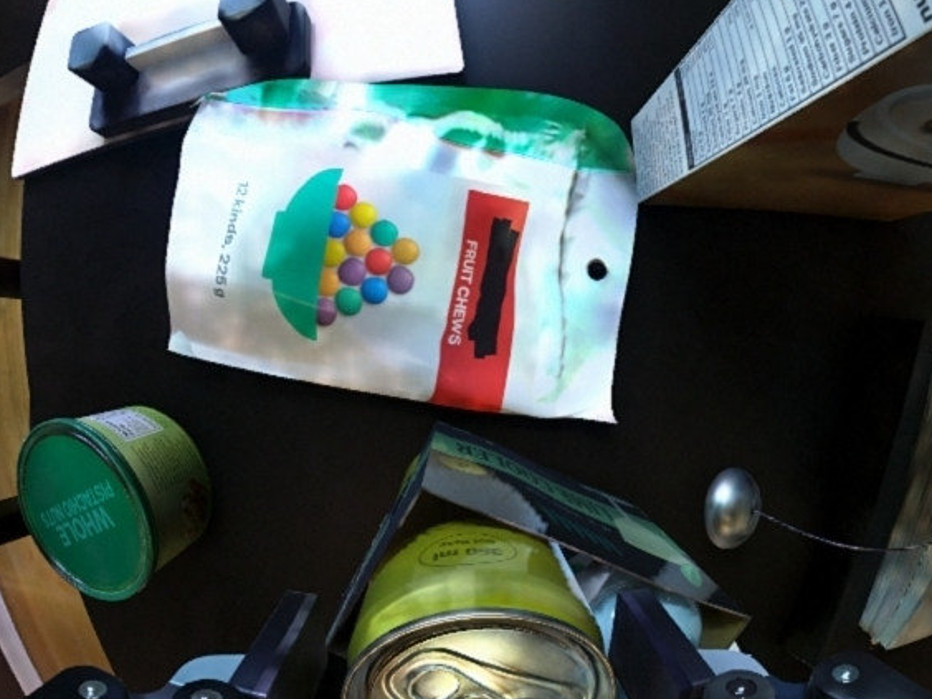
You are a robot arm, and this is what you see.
L/R of the point at (361, 19) w.r.t. gripper:
left
required TCP move to reach the point at (620, 308):
right: 7.4 centimeters, then up: 8.0 centimeters, then forward: 11.3 centimeters
the green lid @ (61, 481) left-right offset from the gripper axis:
left: 17.6 centimeters
the white package @ (468, 288) vertical misalignment, end effector frame:
up: 8.8 centimeters
gripper advance to level with the green lid @ (61, 481):
5.5 centimeters
the point at (787, 458) horizontal side vs hand:
right
tool-frame up/down offset to the point at (361, 19):
up: 23.1 centimeters
